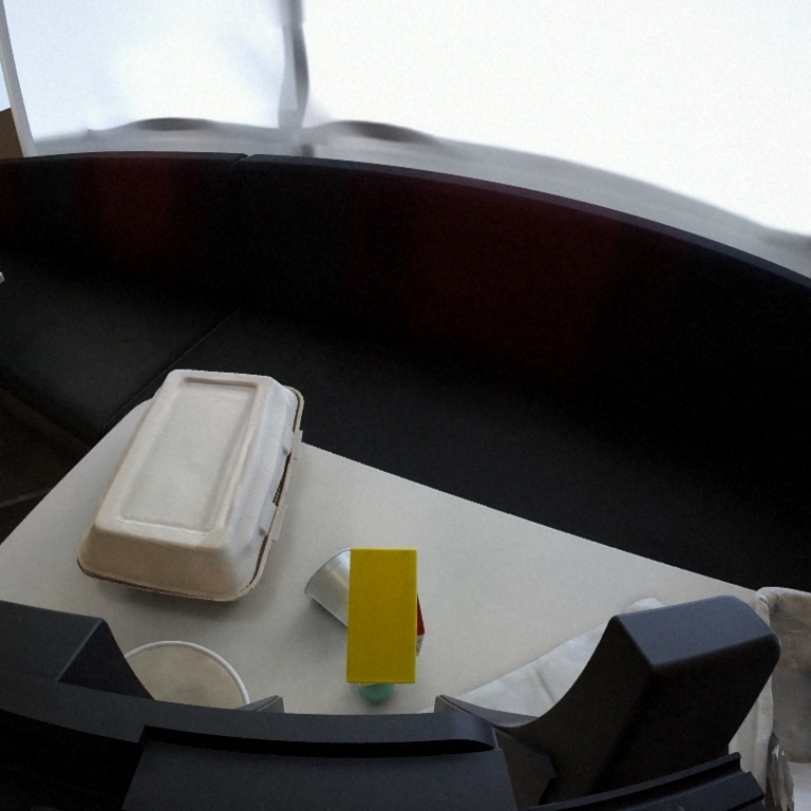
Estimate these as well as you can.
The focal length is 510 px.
**Question:** Determine how far the end effector tips are from the yellow block near <381, 581>. [cm] Just the number.
**Answer:** 7.4

**Question:** What's the distance from the claw tips to the takeout clamshell box near <195, 500> (cm)? Just the number.
**Answer:** 25.1

**Question:** Would you say the end effector should go up or down, in its camera view, to point directly at the surface at <741, 740>?
**Answer:** down

**Question:** From the jaws, how far left or right is the surface at <741, 740> (cm)?
**Answer:** right: 23.9

**Question:** What about the surface at <217, 659>, within 7 cm of the jaw tips?
**Answer:** no

**Question:** Determine the axial distance between the fingertips and the surface at <741, 740>. [cm] Just the number.
**Answer:** 3.2

**Question:** Align with the surface at <615, 557>: left or right?
**Answer:** right

